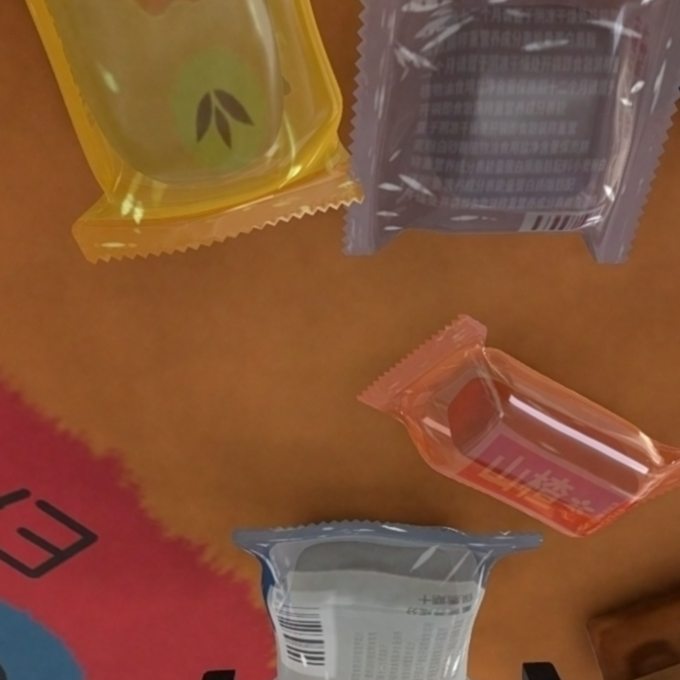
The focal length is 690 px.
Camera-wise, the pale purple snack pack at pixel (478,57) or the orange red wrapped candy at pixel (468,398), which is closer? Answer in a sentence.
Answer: The pale purple snack pack is the nearer one.
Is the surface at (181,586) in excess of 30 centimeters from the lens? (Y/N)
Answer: N
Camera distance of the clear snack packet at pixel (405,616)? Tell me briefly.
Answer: 16.4 centimeters, roughly.
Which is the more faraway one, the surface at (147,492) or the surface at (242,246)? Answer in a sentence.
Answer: The more distant is the surface at (147,492).
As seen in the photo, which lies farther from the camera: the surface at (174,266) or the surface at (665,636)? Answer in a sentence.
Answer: That's the surface at (665,636).
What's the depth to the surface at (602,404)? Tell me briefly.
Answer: 16.5 centimeters.
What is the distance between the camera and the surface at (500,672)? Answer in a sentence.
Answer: It's roughly 22.5 centimeters from the lens.
